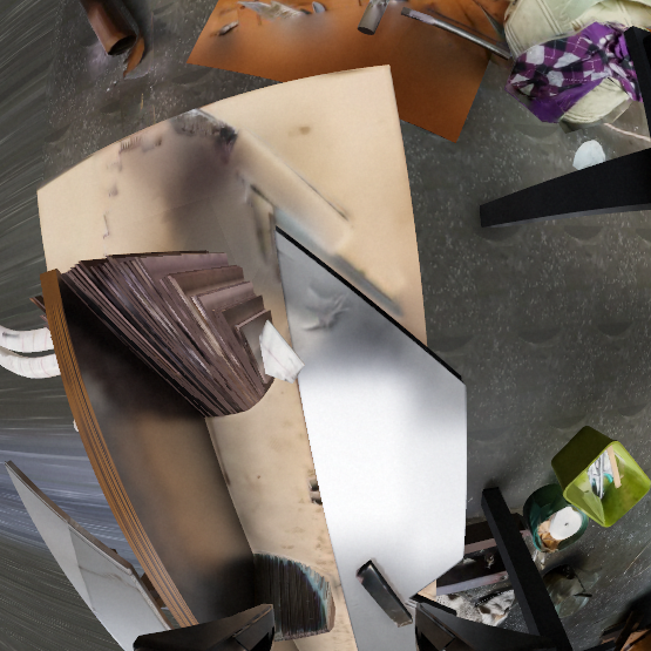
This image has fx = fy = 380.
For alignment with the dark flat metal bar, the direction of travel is right.
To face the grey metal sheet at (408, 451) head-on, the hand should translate 1.4 in to the right and 2.6 in up.
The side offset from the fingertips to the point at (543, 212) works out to 9.2 in to the right.
